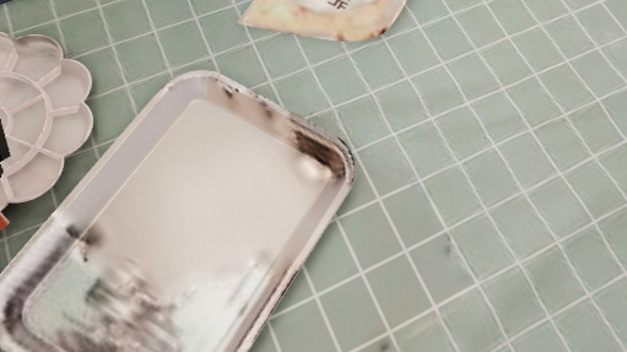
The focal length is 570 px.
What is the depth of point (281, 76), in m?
0.511
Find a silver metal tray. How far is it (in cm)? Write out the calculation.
Position in the image: (246, 166)
Endpoints: (72, 190), (270, 315)
Size in pixels = √((270 - 72)² + (315 - 190)²) = 234 px
True size ≈ 17.9 cm
Distance = focal length · true size / size in pixels = 570 · 17.9 / 234 = 43.6 cm
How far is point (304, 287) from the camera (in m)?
0.426
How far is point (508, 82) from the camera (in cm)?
52.9
